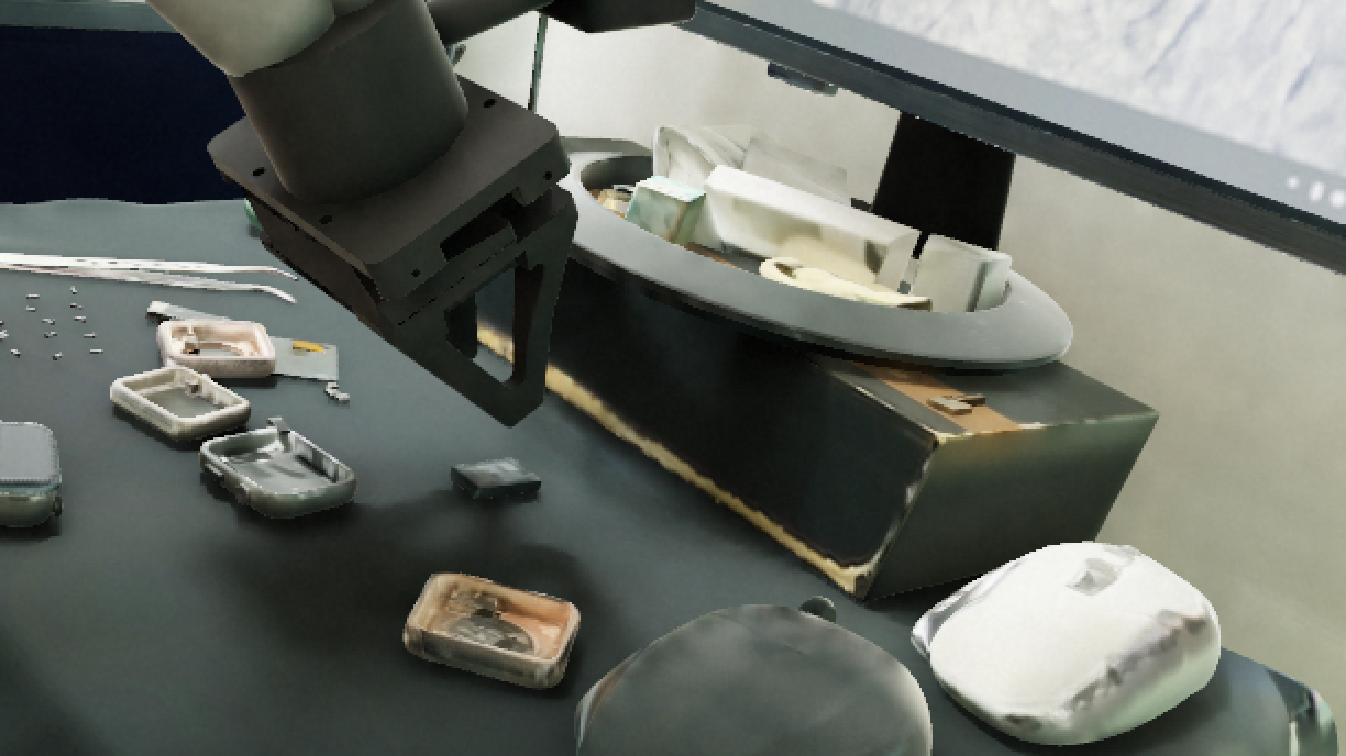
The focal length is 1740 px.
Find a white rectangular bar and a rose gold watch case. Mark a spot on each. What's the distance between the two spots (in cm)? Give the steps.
White rectangular bar: at (854, 240), depth: about 63.2 cm
Rose gold watch case: at (526, 618), depth: about 48.4 cm
Offset across the image: about 16.6 cm
Depth offset = 63.2 - 48.4 = 14.8 cm
Straight-line distance = sqrt(offset across the image^2 + depth offset^2) = sqrt(16.6^2 + 14.8^2) = 22.2 cm
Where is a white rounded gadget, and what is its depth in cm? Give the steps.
Pixel: (1151, 636)
Opposite edges: (1027, 554), (1117, 733)
Apparent span = sqrt((1117 - 1027)^2 + (733 - 554)^2) = 200 px
Real span: about 6.0 cm
Distance = focal length * real span / apparent span = 1740 * 6.0 / 200 = 52.2 cm
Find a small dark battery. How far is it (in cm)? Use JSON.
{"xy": [498, 480], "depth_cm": 55.9}
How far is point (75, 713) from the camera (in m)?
0.41
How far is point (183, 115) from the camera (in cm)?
82.9
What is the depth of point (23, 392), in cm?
57.0
